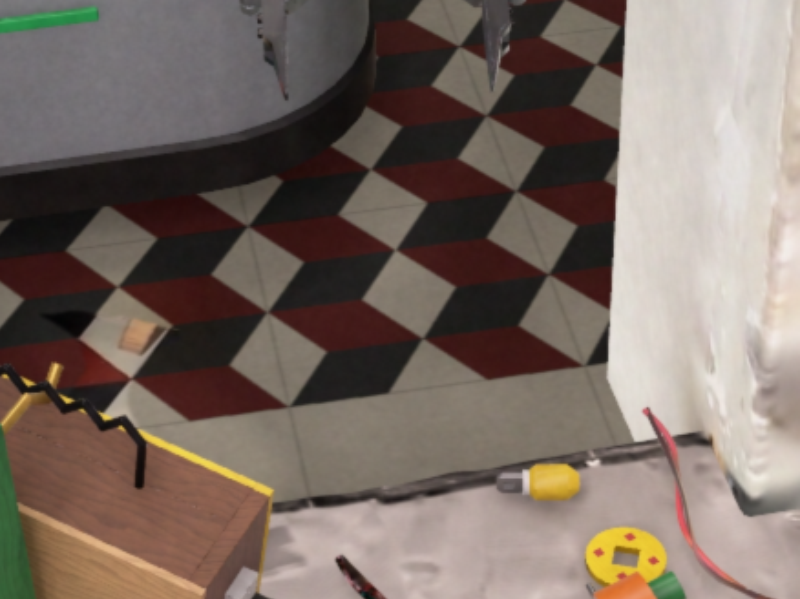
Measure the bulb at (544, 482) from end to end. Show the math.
True span ~ 4.6 cm
Edges: (496, 482), (578, 482)
Span in pixels = 578 - 496 = 82 px
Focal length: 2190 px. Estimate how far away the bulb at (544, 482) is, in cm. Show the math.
Distance from the camera = focal length * true span / span in pixels = 2190 * 4.6 / 82 = 122.9 cm
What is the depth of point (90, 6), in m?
1.481
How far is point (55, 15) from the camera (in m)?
1.476
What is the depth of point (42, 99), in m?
1.520
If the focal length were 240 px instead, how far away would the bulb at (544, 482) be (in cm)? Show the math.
Distance from the camera = focal length * true span / span in pixels = 240 * 4.6 / 82 = 13.5 cm
